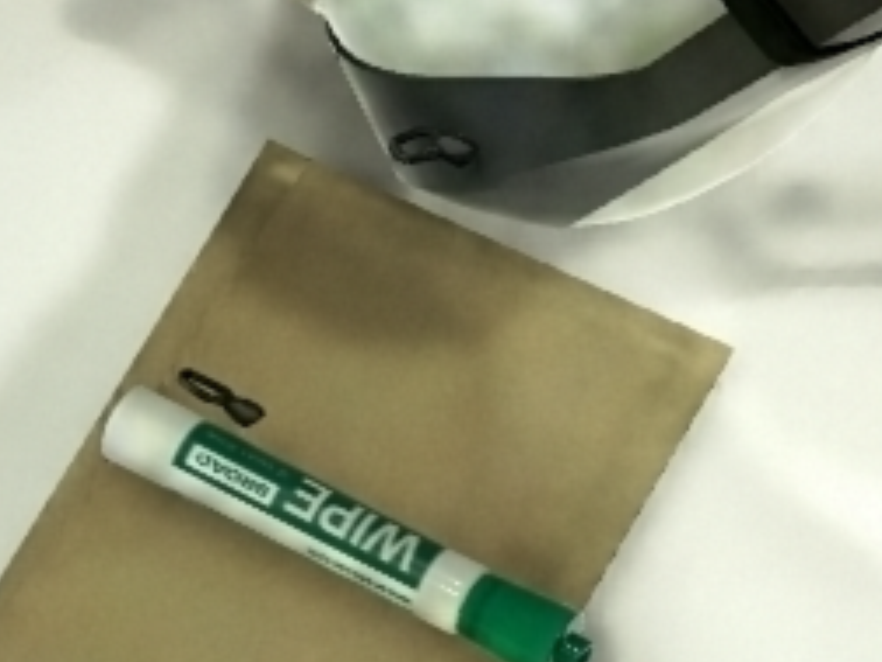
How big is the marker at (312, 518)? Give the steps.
Actual size ~ 9.1 cm
Opposite edges: (112, 415), (464, 597)
Size in the image = sqrt((464 - 112)**2 + (597 - 415)**2) = 396 px
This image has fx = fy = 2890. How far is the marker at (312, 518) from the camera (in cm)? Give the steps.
Depth = focal length * actual size / size in the image = 2890 * 9.1 / 396 = 66.4 cm
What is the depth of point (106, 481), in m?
0.66
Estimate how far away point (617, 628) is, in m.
0.65
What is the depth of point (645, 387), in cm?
66.3
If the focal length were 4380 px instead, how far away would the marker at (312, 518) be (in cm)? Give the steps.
Depth = focal length * actual size / size in the image = 4380 * 9.1 / 396 = 100.7 cm
